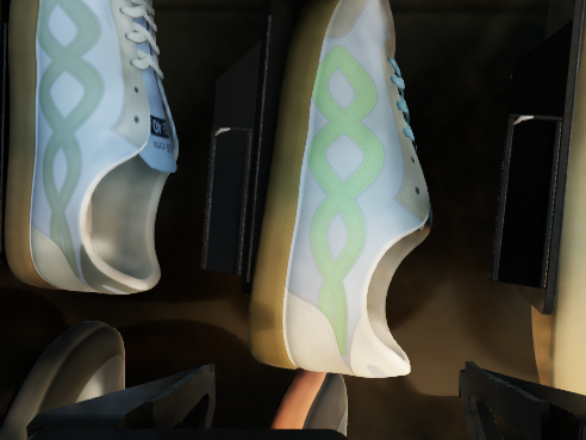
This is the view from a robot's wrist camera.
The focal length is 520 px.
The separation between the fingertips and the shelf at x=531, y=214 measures 112 mm.
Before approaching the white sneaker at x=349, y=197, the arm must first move 9 mm right and 50 mm up.
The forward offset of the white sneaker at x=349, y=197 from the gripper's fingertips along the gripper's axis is 86 mm.
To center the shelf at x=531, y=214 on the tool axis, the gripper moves 88 mm right and 51 mm up.
